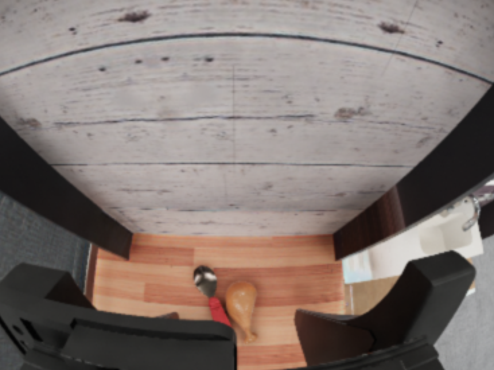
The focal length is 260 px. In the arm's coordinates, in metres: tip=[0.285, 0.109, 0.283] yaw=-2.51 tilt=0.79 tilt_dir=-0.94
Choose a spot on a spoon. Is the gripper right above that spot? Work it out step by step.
Spoon: pixel (205, 283)
Where the gripper would land: (235, 306)
Gap right in the picture ≈ -0.044 m
Gap up in the picture ≈ 0.035 m
Picture right, in the arm's axes = (cos(yaw), sin(yaw)) = (cos(-2.51), sin(-2.51)) = (-0.807, -0.590)
Picture up, in the arm's axes = (-sin(yaw), cos(yaw)) = (0.590, -0.807)
Move = gap right * picture right + gap up * picture up = -0.044 * (-0.807, -0.590) + 0.035 * (0.590, -0.807) = (0.056, -0.002) m
New position = tip + move = (0.285, 0.109) + (0.056, -0.002) = (0.341, 0.107) m
Distance to move = sqrt(0.056^2 + (-0.002)^2) = 0.056 m
Lined up (within 0.02 m)? 0.056 >= 0.02, so no
